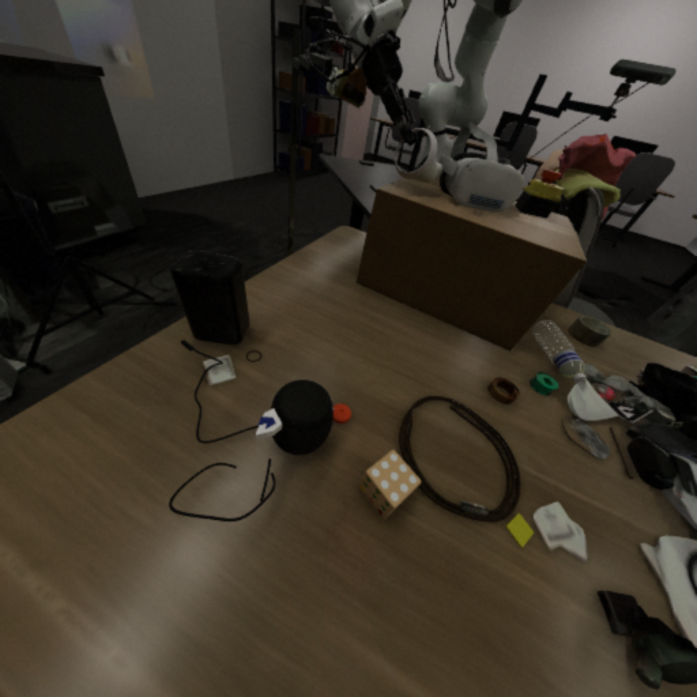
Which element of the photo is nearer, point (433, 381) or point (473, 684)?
point (473, 684)

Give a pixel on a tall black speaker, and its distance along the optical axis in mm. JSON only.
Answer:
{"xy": [223, 294], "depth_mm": 477}

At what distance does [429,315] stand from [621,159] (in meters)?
0.674

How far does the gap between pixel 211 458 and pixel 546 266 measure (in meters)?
0.725

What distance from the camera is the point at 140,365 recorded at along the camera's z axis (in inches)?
19.66

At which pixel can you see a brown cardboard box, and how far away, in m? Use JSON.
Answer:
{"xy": [406, 259], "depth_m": 0.716}

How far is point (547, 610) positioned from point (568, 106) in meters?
1.647

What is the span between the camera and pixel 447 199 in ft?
2.300

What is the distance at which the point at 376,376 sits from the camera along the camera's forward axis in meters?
0.581

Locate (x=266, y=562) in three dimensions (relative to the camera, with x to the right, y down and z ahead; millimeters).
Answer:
(-100, 260, 336)

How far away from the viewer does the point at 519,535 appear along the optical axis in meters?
0.405

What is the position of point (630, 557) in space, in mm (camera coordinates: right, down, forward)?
(423, 313, 415)

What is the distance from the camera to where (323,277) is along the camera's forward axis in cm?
82.3

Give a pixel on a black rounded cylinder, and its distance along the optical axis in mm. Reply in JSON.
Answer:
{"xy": [302, 410], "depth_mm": 376}

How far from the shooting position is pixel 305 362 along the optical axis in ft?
1.880

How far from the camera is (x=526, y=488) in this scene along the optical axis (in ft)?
1.520

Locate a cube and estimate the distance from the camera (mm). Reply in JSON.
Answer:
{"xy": [383, 474], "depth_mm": 381}

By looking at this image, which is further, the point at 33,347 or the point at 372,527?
the point at 33,347

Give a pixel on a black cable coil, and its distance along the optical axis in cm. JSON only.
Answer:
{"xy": [515, 477], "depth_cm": 46.4}

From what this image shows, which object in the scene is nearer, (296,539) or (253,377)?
(296,539)

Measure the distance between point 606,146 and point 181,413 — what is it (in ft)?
3.971

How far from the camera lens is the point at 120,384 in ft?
1.530
